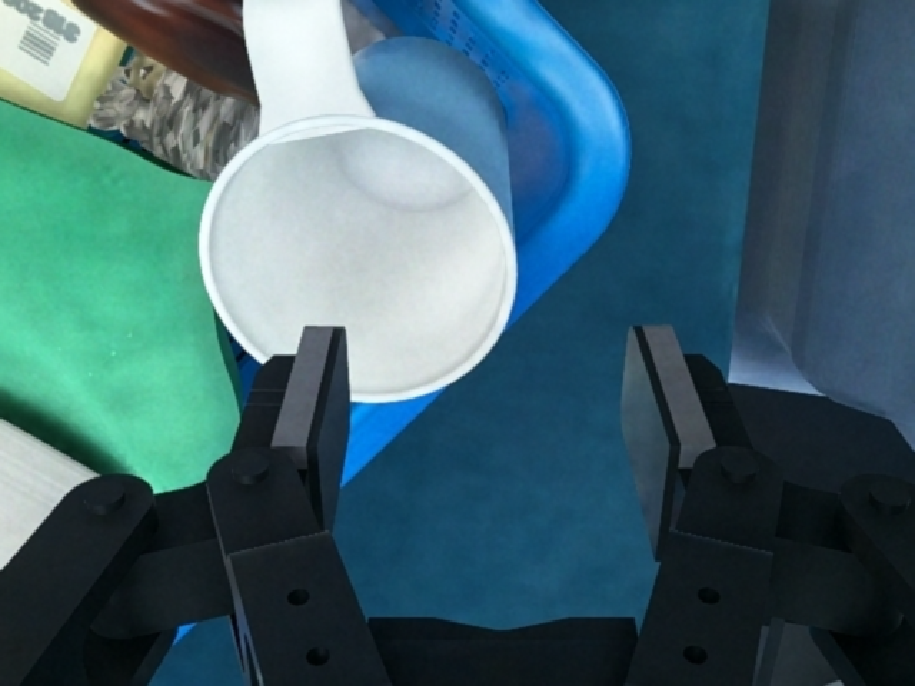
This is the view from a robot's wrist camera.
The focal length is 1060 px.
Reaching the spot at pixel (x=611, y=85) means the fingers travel 3.7 cm to the right, 1.1 cm up and 13.4 cm forward.
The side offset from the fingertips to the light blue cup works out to 4.6 cm to the left.
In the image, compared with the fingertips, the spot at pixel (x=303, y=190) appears higher.
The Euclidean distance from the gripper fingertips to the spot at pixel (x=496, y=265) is 10.9 cm.
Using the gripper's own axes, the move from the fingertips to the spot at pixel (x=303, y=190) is 5.3 cm to the left, 2.9 cm down and 15.3 cm forward.
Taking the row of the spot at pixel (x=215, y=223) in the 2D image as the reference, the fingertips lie below it.
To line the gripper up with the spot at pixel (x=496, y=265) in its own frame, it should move 0.6 cm to the right and 3.0 cm down.
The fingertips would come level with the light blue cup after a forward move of 16.1 cm.
